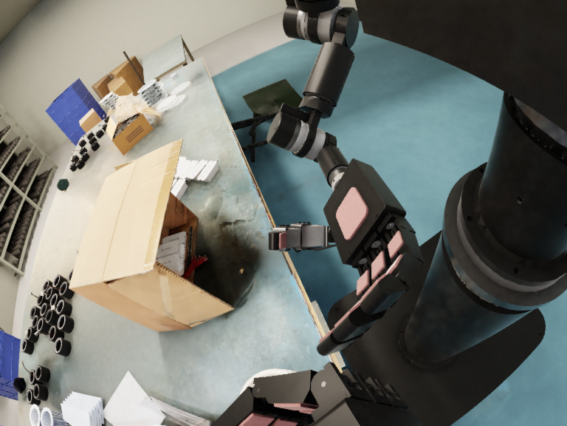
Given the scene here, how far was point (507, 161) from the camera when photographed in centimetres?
15.0

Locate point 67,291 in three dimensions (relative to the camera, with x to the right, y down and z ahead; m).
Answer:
(-0.773, 0.279, 0.756)

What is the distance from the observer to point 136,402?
1.614 feet

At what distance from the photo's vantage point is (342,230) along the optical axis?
1.281 ft

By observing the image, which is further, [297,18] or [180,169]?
[180,169]

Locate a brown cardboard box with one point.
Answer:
[129,237]

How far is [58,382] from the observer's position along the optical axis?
0.576 metres

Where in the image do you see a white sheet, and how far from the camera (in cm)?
[128,401], 49.7 cm

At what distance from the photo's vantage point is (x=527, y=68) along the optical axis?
77 mm

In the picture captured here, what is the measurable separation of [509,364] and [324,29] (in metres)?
1.008

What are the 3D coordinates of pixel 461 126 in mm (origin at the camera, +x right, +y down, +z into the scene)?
(1258, -615, 1622)

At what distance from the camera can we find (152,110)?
4.377 ft

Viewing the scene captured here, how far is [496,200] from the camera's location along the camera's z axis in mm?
178

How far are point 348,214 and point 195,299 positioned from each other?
1.011 feet

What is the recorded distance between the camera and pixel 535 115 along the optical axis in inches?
4.31

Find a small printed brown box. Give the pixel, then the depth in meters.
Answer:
[131, 119], 1.300 meters

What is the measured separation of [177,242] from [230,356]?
323mm

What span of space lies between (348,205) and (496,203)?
22.8cm

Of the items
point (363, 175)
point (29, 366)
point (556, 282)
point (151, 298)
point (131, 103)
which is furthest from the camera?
point (131, 103)

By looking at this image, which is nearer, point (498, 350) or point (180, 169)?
point (498, 350)
